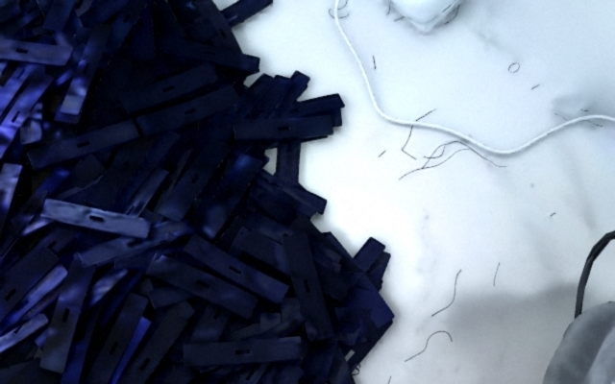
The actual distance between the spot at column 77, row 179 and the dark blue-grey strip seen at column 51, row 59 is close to 11.4 cm.
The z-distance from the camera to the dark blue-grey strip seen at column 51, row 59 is 108.2 cm.
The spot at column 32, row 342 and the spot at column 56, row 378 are 4.2 cm apart.
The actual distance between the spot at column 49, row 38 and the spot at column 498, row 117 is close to 42.1 cm.
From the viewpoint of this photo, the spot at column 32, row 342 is 102.0 cm away.
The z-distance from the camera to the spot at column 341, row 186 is 111.3 cm.
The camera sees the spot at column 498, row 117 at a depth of 114.8 cm.
